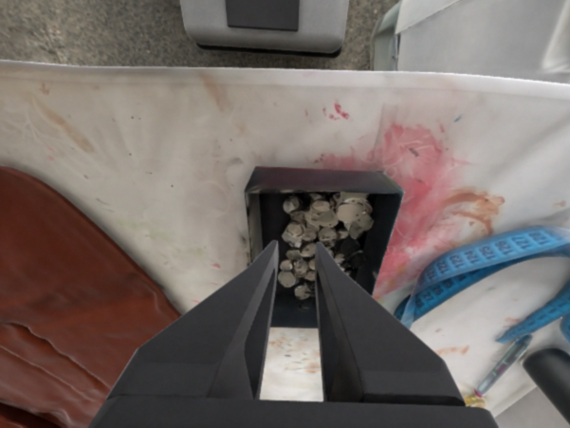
Along the approach axis, how far is the grey pen seen at (505, 360) ahead of the jaws?
A: 13 mm B: 30 mm
B: 30 mm

Report the distance the surface at (63, 153) lies ahead of the fingertips along the gripper's heading.
A: 36 mm B: 67 mm
A: 36 mm

I need to know whether the surface at (467, 264) is less than 60 mm from the hand's fingertips.
A: No B: Yes
A: No

Q: Based on the wrist camera image, which vertical direction must the end effector shift to point directly at the grey pen seen at (505, 360)?
A: down B: up
A: down

Shift the hand to face the surface at (63, 153): how much over and up or down?
A: right: 147 mm, down: 44 mm B: left: 147 mm, down: 44 mm C: left: 147 mm, up: 44 mm D: right: 147 mm, up: 44 mm
C: left: 147 mm, up: 44 mm

Is the grey pen seen at (505, 360) sitting left or right of the fingertips?
A: left B: right
B: right

